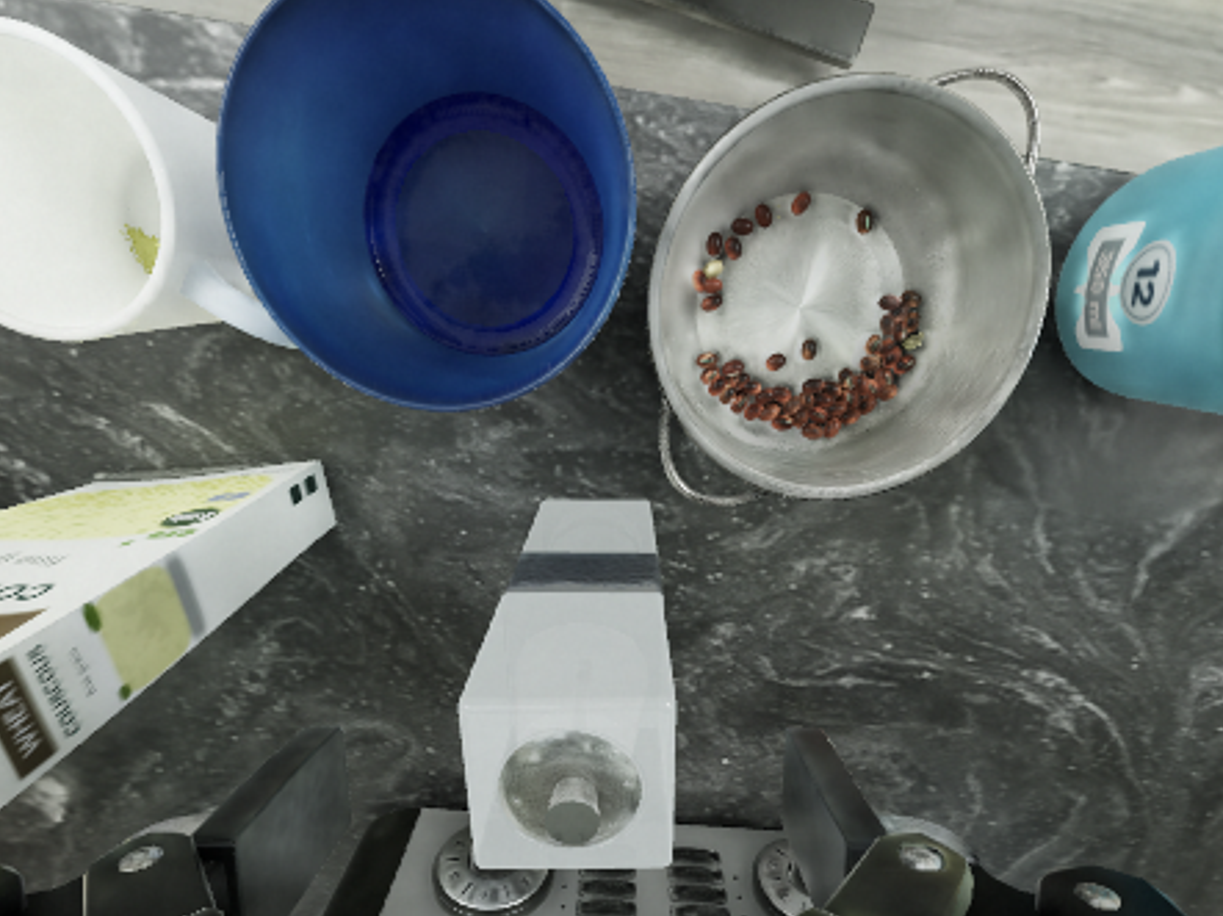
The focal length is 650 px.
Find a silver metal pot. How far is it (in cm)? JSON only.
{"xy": [991, 291], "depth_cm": 21.9}
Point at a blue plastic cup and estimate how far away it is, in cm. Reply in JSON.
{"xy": [463, 228], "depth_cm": 18.6}
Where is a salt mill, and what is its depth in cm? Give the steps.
Position in the image: (590, 657)
Opposite edges: (465, 684), (672, 684)
Size in pixels = 672 - 465 = 207 px
Physical size: about 4.5 cm
Depth = focal length * physical size / size in pixels = 650 * 4.5 / 207 = 14.1 cm
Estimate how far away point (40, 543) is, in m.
0.194
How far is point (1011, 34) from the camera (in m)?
0.943
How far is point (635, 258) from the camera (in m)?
0.246
